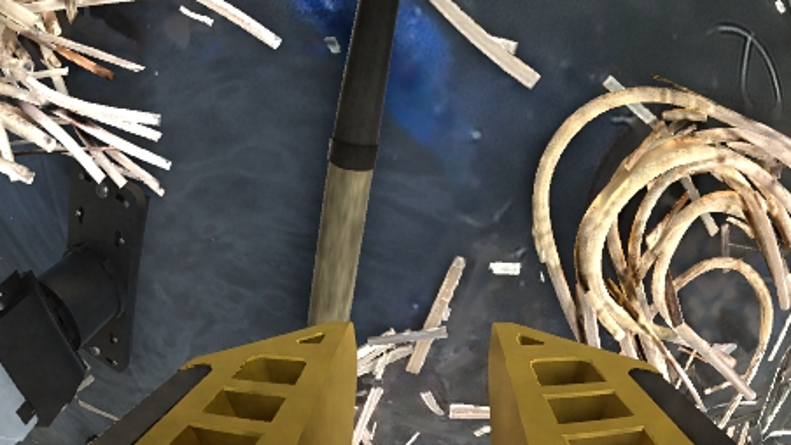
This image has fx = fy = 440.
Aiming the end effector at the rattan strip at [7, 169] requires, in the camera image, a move up.
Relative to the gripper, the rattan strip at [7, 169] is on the left.
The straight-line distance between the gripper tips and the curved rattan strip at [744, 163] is twenty-two centimetres.
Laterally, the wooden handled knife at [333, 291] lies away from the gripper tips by six centimetres to the left.
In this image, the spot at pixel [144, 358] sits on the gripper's left.
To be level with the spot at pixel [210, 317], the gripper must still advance seventeen centimetres.
